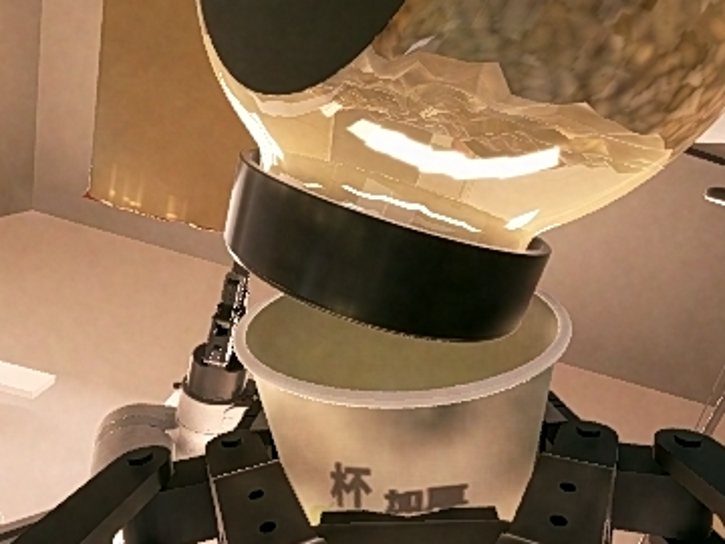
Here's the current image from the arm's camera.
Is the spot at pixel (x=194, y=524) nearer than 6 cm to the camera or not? no
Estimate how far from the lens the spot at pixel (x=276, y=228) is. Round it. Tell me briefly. Maybe 7 cm.
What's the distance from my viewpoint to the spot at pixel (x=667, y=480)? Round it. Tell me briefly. I'd estimate 9 cm.
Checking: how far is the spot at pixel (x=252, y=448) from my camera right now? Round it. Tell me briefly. Roughly 10 cm.
